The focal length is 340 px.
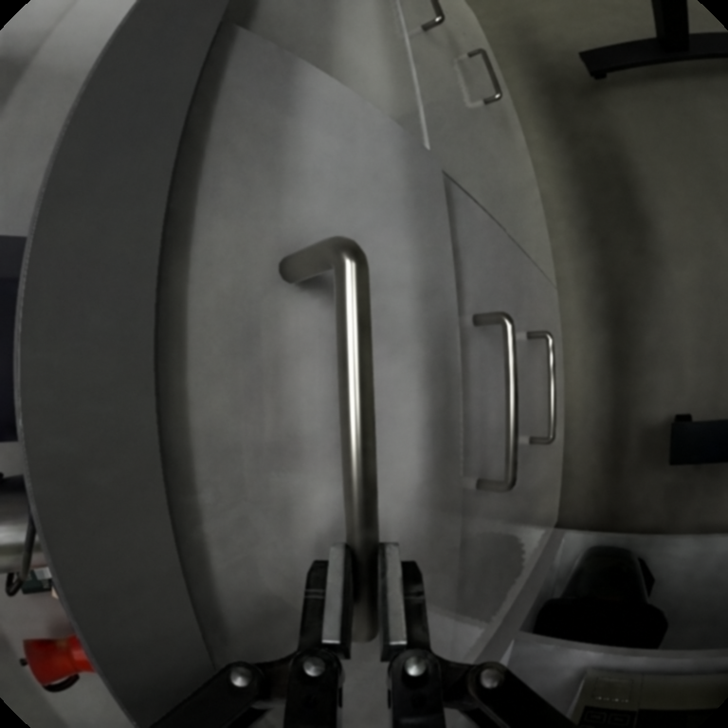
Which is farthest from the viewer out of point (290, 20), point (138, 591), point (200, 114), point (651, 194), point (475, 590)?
point (651, 194)

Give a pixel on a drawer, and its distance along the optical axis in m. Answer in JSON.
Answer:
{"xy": [449, 126], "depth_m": 0.283}

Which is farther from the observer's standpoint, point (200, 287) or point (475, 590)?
point (475, 590)

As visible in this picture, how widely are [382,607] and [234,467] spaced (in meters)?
0.06

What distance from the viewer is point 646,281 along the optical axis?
0.60 m

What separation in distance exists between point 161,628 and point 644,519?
0.97 m

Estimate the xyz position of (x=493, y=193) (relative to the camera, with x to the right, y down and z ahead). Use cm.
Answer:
(15.7, -20.7, 35.8)

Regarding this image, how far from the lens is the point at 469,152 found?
12.41 inches

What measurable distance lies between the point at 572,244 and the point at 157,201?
91.9 cm

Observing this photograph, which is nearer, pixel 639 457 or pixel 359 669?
pixel 359 669

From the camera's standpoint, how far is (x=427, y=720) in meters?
0.05

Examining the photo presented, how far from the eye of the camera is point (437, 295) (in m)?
0.21

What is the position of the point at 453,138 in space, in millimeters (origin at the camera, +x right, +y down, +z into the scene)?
(91, -228, 285)

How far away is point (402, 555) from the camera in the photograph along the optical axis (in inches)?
6.67

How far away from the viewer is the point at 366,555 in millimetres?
95

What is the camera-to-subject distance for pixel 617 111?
22.43 inches

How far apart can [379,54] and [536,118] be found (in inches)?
34.36

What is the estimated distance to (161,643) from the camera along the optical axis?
0.197 feet
